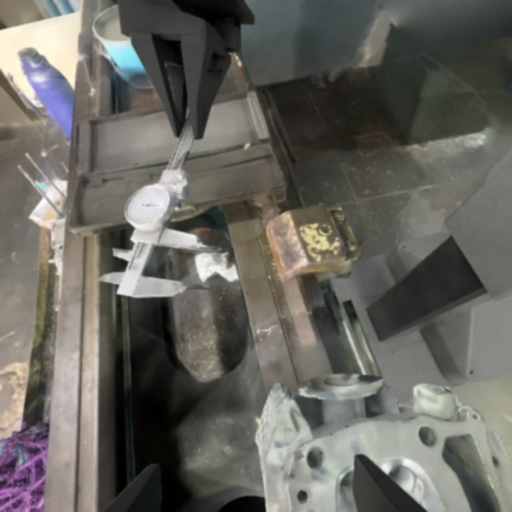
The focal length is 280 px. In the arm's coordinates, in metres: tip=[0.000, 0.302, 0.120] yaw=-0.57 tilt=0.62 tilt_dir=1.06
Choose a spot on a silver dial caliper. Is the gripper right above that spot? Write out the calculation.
Silver dial caliper: at (149, 233)
Where the gripper would land: (265, 425)
Error right in the image: about -0.088 m
Error up in the image: about 0.138 m
Image right, in the arm's axes = (cos(yaw), sin(yaw)) = (cos(-0.57), sin(-0.57)) = (0.842, -0.540)
Image up, in the arm's axes = (-sin(yaw), cos(yaw)) = (0.540, 0.842)
Move = error right * image right + error up * image up = -0.088 * (0.842, -0.540) + 0.138 * (0.540, 0.842) = (0.000, 0.164) m
New position = tip + move = (0.000, 0.302) + (0.000, 0.164) = (0.000, 0.466) m
Distance to move = sqrt(0.000^2 + 0.164^2) = 0.164 m
Lined up (within 0.02 m)? 0.164 >= 0.02, so no
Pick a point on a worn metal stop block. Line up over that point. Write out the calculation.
Worn metal stop block: at (319, 253)
Where the gripper would land: (265, 425)
Error right in the image: about 0.068 m
Error up in the image: about 0.175 m
Image right, in the arm's axes = (cos(yaw), sin(yaw)) = (cos(-0.57), sin(-0.57)) = (0.842, -0.540)
Image up, in the arm's axes = (-sin(yaw), cos(yaw)) = (0.540, 0.842)
Move = error right * image right + error up * image up = 0.068 * (0.842, -0.540) + 0.175 * (0.540, 0.842) = (0.152, 0.111) m
New position = tip + move = (0.000, 0.302) + (0.152, 0.111) = (0.152, 0.413) m
Distance to move = sqrt(0.152^2 + 0.111^2) = 0.188 m
Lined up to begin with (within 0.02 m)? 0.188 >= 0.02, so no
